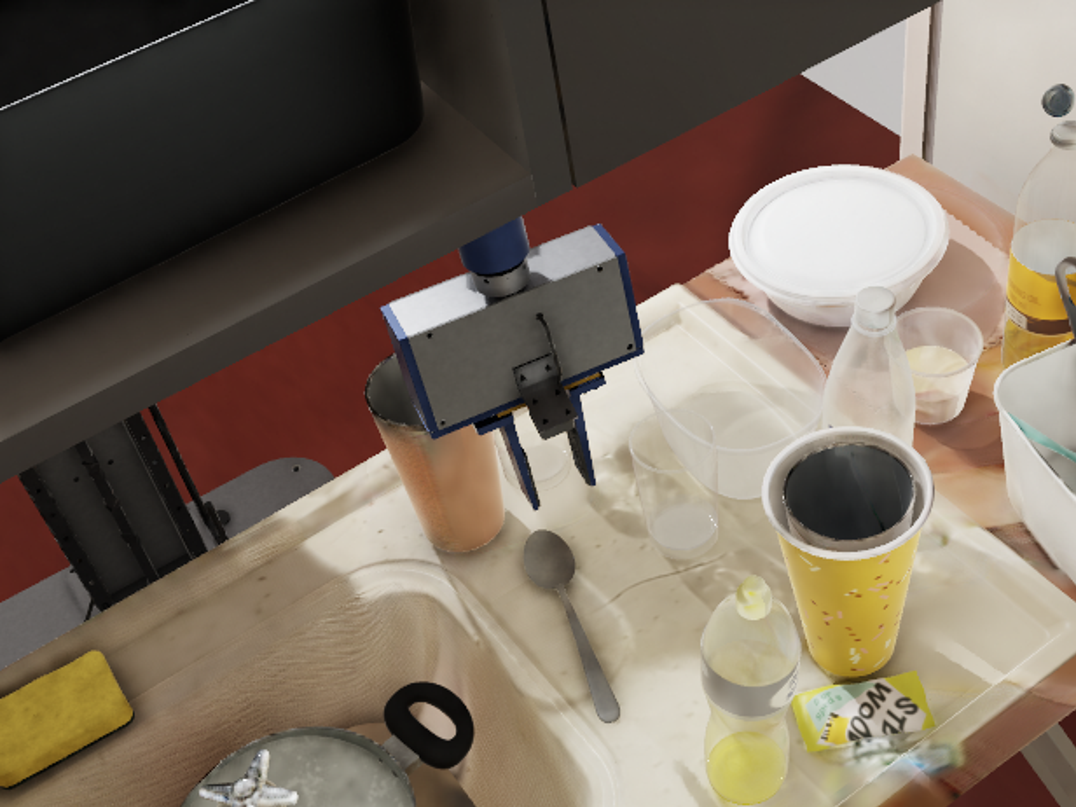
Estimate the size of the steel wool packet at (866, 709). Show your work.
Actual span ≈ 9.6 cm
Edges: (798, 723), (925, 698)
Span in pixels = sqrt((925 - 798)^2 + (723 - 698)^2) = 129 px
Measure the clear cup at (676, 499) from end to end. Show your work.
Actual span ≈ 12.4 cm
Edges: (669, 408), (681, 558)
Span in pixels = sqrt((681 - 669)^2 + (558 - 408)^2) = 150 px
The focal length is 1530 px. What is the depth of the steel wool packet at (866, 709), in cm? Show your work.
Distance from the camera = focal length * actual span / span in pixels = 1530 * 9.6 / 129 = 113.9 cm
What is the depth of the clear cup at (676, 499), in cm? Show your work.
Distance from the camera = focal length * actual span / span in pixels = 1530 * 12.4 / 150 = 126.5 cm
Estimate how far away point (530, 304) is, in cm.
96.6
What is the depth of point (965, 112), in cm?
163.7
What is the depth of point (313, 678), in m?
1.253
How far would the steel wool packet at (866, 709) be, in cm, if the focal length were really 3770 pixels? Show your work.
Distance from the camera = focal length * actual span / span in pixels = 3770 * 9.6 / 129 = 280.6 cm
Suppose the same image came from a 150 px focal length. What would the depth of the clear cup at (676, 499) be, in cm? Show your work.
Distance from the camera = focal length * actual span / span in pixels = 150 * 12.4 / 150 = 12.4 cm
